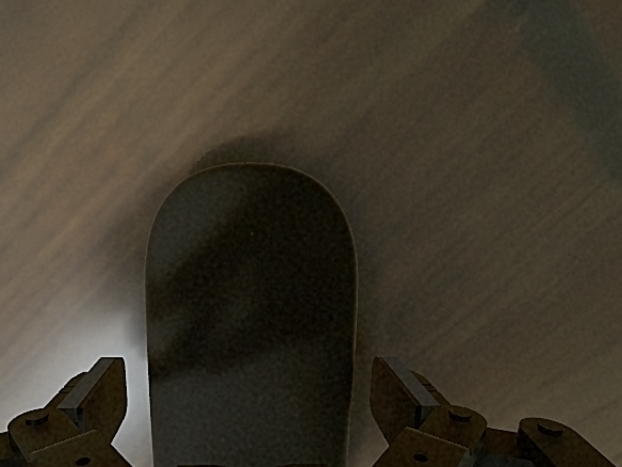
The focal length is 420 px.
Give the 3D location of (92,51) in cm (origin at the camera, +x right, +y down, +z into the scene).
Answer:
(-7.4, -5.9, 14.2)

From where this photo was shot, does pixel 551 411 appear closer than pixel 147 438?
No

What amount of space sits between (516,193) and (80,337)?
0.173m

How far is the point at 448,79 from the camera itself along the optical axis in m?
0.162

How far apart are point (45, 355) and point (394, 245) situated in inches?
5.55

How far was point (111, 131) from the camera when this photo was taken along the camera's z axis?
14.4 cm

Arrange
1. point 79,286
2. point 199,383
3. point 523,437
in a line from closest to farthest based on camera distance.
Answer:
point 523,437 < point 199,383 < point 79,286

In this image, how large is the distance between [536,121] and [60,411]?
17.9cm

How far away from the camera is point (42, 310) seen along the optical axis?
145 mm

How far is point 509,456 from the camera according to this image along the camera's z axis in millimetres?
94

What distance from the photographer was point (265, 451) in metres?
0.126

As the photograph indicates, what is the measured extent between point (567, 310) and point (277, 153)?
5.15 inches

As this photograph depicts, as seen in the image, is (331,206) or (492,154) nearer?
(331,206)

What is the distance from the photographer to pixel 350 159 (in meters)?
0.159

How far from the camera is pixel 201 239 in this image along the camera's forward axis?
0.398ft

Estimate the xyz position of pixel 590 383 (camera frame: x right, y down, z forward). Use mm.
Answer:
(115, 65, 184)

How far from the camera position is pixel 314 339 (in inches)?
4.99

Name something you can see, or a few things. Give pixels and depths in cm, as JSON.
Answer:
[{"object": "glasses case", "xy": [233, 256], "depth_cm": 12.2}]
